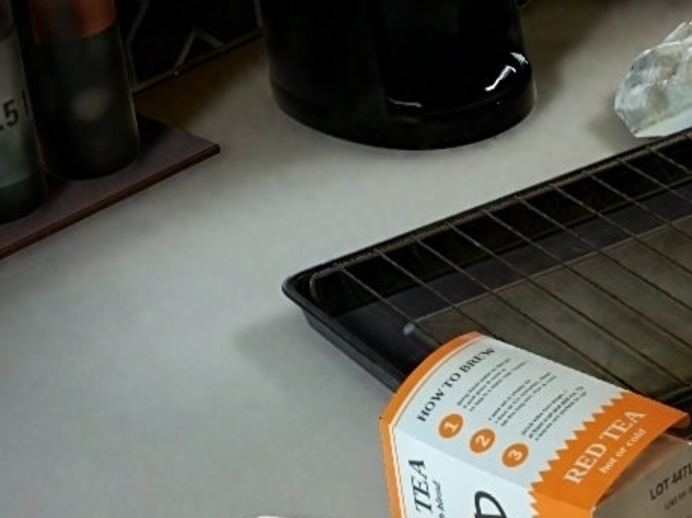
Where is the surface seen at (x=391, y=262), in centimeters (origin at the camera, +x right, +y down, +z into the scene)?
(2.4, 0.2, 159.0)

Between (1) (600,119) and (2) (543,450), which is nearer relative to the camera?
(2) (543,450)

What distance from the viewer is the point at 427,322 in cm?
157.9

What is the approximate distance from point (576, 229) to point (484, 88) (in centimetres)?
18.3

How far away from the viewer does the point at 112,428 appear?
1533mm

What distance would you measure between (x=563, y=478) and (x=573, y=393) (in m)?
0.051

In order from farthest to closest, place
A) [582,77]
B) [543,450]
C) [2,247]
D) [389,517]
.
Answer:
1. [582,77]
2. [2,247]
3. [389,517]
4. [543,450]

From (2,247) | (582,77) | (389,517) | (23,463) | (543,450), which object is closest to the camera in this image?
(543,450)

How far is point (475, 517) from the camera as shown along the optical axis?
1.306m

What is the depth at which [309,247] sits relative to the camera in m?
1.683

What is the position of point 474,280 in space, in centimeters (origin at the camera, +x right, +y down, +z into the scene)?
(6.7, 1.1, 156.0)

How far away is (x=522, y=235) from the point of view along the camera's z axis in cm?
159.6

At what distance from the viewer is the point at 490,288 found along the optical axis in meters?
1.608

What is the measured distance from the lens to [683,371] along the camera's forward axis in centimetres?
149.8

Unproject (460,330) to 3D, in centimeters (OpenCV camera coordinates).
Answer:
(6.0, 3.7, 156.6)

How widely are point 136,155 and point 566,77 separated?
269 mm

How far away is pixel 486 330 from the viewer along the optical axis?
1.512m

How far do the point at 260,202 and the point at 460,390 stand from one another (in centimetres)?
44.1

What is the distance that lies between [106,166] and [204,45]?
0.584 feet

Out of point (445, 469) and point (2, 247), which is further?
point (2, 247)

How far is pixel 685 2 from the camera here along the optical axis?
191.8 centimetres

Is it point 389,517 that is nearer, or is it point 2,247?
point 389,517

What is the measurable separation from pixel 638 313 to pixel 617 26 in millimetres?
430
